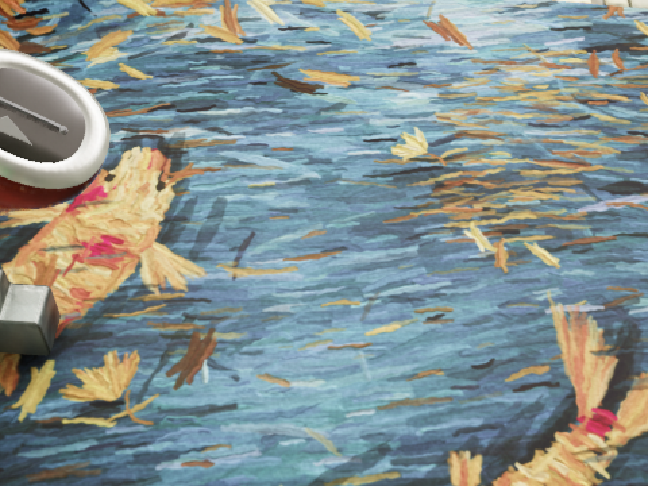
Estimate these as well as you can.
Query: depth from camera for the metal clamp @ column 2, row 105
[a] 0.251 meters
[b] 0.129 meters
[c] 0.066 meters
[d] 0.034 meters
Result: a
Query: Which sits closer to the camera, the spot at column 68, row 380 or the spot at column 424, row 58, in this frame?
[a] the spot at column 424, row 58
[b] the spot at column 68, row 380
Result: b
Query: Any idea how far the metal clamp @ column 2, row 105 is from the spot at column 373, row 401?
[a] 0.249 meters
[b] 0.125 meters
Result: a
